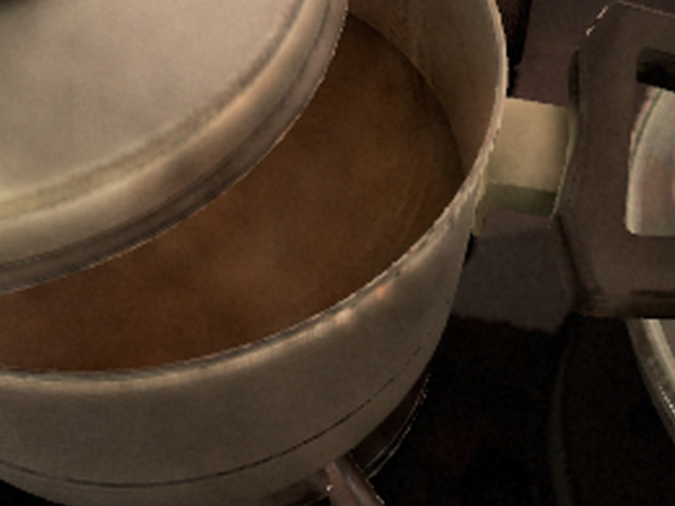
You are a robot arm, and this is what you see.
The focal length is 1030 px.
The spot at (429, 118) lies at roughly 28.4 cm from the camera.
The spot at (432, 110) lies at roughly 28.5 cm from the camera.
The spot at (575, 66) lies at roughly 22.8 cm from the camera.
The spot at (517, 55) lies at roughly 41.1 cm from the camera.
